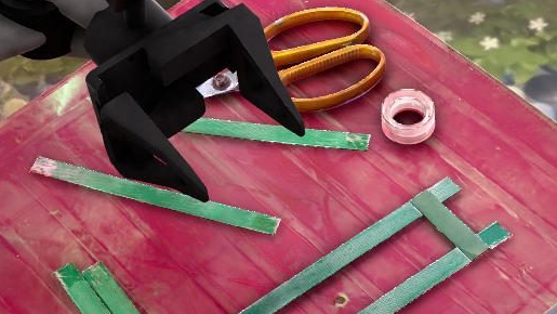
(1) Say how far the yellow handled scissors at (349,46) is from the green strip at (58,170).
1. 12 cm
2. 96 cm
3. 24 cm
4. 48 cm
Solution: 3
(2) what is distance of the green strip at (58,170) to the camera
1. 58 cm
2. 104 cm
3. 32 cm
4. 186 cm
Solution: 2
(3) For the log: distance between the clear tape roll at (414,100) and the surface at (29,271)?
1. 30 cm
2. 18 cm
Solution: 1
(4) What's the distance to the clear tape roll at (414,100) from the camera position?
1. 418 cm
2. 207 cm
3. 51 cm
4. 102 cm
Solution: 4
